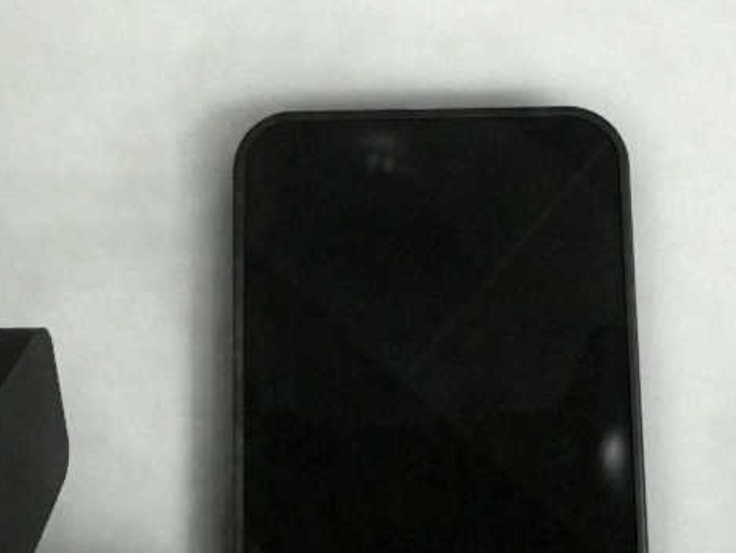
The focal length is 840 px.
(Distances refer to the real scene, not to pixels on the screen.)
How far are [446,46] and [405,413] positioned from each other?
6.7 centimetres

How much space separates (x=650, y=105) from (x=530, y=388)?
0.06 meters

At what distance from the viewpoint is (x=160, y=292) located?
151 mm

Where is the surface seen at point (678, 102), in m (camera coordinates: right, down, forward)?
(0.056, -0.032, 0.152)

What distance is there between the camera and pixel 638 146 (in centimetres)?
15.2

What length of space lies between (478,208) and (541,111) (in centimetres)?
2.0

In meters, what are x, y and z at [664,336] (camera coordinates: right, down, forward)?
(0.052, 0.010, 0.150)

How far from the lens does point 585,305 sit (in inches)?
5.55

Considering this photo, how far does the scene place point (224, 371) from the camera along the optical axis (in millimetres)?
150

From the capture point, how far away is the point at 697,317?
0.493 feet

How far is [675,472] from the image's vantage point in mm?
149

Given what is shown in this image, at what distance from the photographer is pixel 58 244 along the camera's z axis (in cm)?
15.1

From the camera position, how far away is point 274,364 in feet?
0.46

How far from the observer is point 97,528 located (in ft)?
0.49

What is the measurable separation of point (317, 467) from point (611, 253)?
0.197 feet

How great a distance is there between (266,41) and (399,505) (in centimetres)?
8.5

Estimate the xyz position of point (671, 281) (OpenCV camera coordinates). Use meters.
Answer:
(0.054, 0.001, 0.151)
